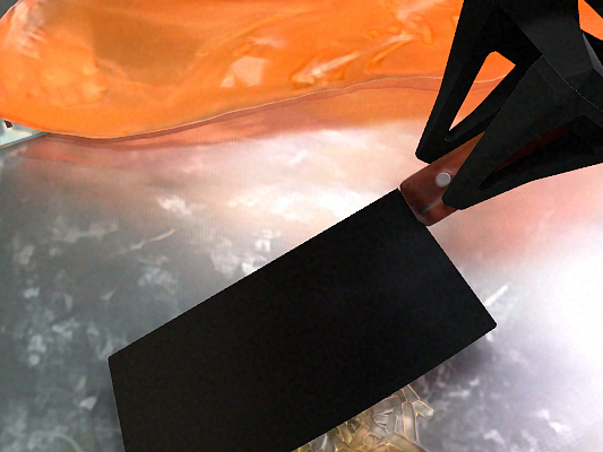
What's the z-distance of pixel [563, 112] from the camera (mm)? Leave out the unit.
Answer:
229
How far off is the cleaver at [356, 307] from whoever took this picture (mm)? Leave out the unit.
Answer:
294
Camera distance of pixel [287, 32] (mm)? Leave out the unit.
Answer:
417
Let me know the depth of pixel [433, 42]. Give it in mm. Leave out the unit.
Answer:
381
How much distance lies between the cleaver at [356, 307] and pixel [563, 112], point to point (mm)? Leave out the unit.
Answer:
122
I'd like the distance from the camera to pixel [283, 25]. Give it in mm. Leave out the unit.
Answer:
423
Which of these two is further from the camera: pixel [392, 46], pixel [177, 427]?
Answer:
pixel [392, 46]
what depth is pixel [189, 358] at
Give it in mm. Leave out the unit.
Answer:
318
